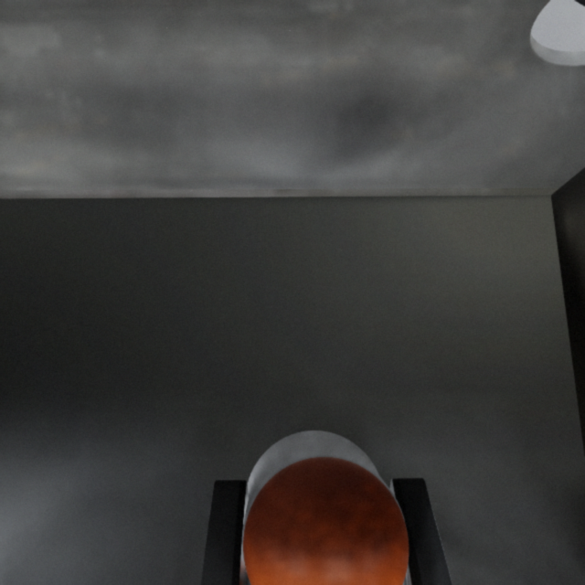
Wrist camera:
Q1. distance camera pixel column 329, row 558
[A] 28.3cm [B] 8.7cm [C] 51.0cm [D] 15.6cm
A1. B

Q2. What's the distance to pixel column 363, row 574 from the camera position?
[A] 29.3cm [B] 8.7cm [C] 4.7cm [D] 15.9cm
A2. B

Q3. How much distance separates the camera from pixel column 267, row 478?
[A] 10.3cm [B] 34.3cm [C] 18.8cm [D] 62.7cm
A3. A

Q4. From where this photo was taken, how far away is pixel column 256, row 494?
[A] 6.1cm [B] 10.2cm [C] 3.6cm [D] 2.2cm
A4. B

Q5. In this image, is pixel column 390, row 537 over 5cm away from the camera?
[A] Yes [B] No
A5. A

Q6. If I'm looking through this camera, how far away is pixel column 416, row 486?
[A] 5.4cm [B] 11.2cm
A6. B

Q7. the depth at pixel column 418, row 557?
[A] 10.0cm [B] 4.7cm [C] 6.9cm
A7. A

